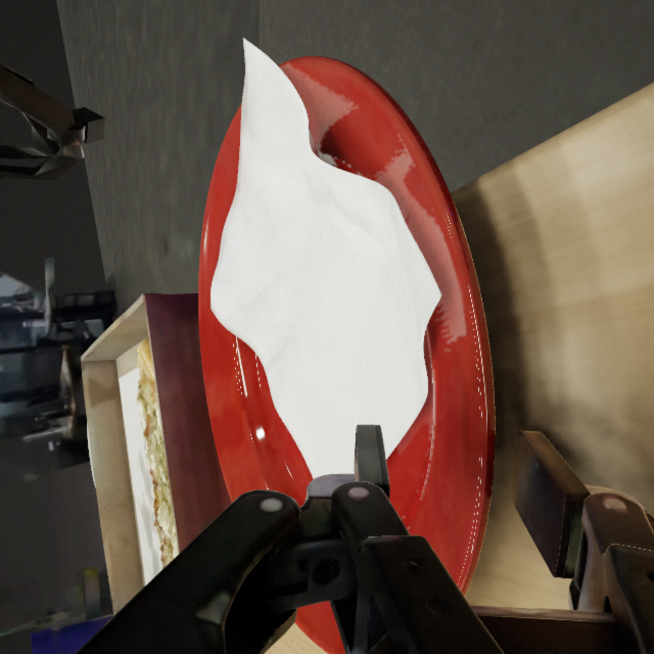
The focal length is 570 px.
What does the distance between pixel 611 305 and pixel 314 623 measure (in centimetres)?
20.0

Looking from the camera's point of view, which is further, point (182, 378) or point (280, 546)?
point (182, 378)

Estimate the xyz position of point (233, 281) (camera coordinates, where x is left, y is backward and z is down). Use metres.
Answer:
(0.056, -0.338, -0.027)

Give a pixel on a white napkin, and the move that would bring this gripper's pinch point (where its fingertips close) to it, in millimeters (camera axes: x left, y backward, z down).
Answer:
(354, 237), offset (23, -64, -75)

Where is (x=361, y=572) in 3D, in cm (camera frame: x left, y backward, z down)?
(-0.6, -9.9, 4.3)

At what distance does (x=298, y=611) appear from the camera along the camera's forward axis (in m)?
0.275

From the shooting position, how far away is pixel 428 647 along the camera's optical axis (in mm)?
74

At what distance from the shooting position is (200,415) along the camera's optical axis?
422 mm

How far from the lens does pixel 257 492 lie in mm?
118

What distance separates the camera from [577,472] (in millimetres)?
158

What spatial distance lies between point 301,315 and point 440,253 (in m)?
0.126

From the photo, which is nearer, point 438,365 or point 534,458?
point 534,458

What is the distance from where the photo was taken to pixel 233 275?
13.27 inches

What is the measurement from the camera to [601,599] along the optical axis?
0.099 metres

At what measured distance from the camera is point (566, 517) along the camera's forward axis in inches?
5.07

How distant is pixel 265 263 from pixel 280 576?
0.226 m

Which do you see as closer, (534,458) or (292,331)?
(534,458)

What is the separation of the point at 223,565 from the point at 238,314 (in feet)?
0.835
